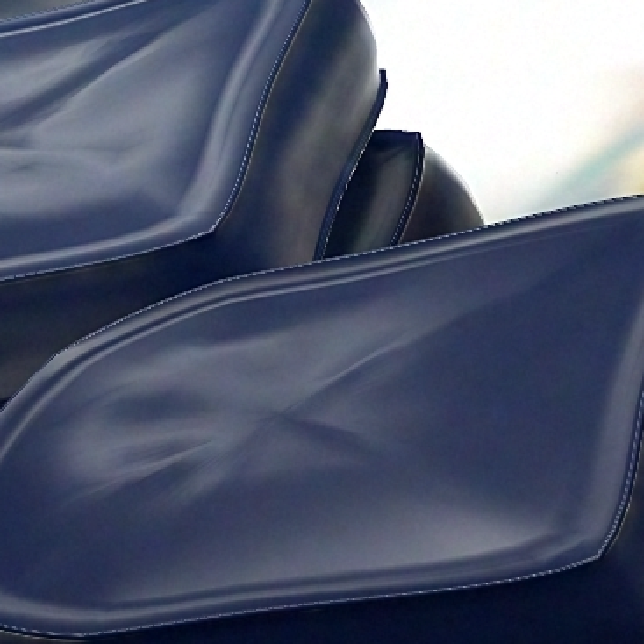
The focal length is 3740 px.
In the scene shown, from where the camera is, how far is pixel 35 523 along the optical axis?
215.6cm

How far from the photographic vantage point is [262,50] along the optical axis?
96.51 inches

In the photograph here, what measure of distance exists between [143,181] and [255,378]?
25.8 cm

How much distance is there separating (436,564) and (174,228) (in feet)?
1.405

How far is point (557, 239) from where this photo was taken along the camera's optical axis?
7.054 ft

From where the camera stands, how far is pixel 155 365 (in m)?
2.220

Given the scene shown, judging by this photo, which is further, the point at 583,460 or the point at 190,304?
the point at 190,304

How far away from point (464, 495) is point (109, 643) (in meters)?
0.219

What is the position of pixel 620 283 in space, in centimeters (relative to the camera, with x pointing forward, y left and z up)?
(209.0, -16.7, 2.2)

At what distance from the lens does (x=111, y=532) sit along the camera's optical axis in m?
2.115

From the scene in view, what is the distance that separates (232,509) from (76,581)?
10.1 centimetres

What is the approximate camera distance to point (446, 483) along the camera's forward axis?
201.2 centimetres

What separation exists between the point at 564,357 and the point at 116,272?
387 millimetres

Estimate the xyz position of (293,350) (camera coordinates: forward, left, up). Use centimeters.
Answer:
(216.6, 1.6, -1.6)

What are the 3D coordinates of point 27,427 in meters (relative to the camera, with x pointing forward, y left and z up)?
(2.242, 0.176, -0.063)

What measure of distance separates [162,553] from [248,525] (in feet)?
0.177

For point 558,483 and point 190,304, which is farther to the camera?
point 190,304

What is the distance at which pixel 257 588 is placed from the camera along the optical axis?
79.90 inches

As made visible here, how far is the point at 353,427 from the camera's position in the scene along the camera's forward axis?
6.829ft

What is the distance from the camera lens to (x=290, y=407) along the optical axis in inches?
83.52
